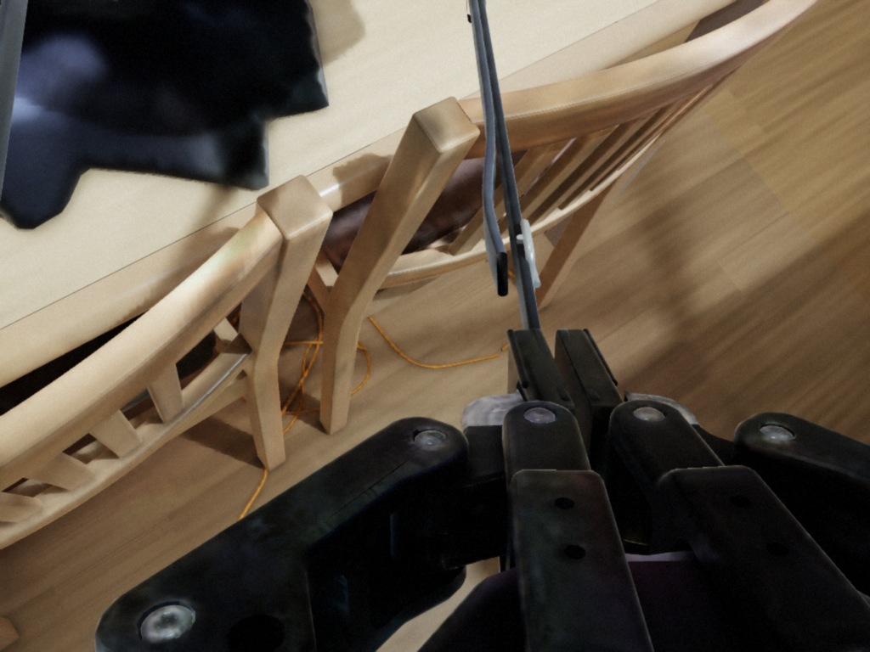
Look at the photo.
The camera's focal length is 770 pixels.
Input: how far left-right is the wooden chair seen at x=178, y=340 relative to the hand
Output: Left 150 mm
Input: What forward advance puts the fingertips level with the wooden chair seen at x=178, y=340?
Output: 225 mm
